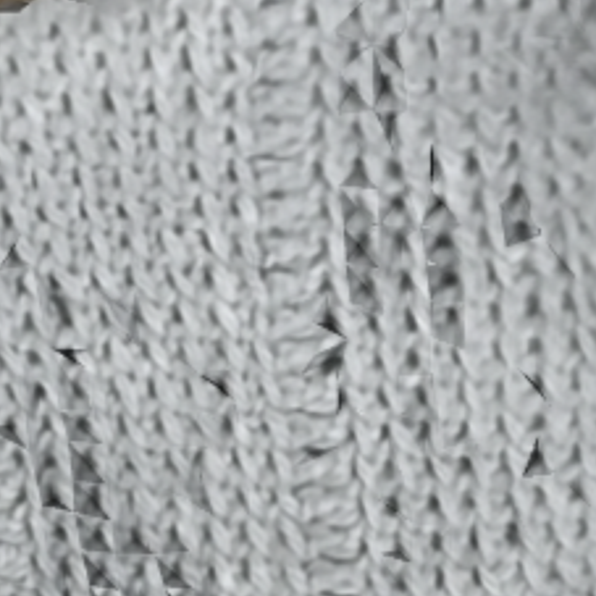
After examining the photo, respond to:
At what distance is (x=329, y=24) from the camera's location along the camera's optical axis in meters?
0.201

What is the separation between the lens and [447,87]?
201 mm

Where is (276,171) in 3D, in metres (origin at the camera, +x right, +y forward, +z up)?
(-0.003, 0.208, 0.020)

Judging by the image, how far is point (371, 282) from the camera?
212 mm

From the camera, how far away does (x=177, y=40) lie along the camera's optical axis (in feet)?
0.671

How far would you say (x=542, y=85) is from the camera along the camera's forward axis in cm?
20.0

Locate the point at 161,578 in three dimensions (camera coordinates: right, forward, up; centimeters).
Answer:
(-2.3, 22.8, -4.8)

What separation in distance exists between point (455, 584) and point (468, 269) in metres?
0.055

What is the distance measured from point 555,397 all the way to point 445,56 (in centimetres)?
5.9

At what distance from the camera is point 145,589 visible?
0.229 metres

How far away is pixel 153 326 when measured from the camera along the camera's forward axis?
0.218m

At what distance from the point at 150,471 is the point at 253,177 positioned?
0.176 ft

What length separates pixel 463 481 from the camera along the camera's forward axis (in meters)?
0.218

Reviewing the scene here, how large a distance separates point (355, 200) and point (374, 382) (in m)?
0.031

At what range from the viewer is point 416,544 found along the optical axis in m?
0.222

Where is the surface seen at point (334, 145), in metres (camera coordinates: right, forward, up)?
(0.006, 0.206, 0.024)

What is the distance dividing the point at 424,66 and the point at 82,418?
8.2 centimetres
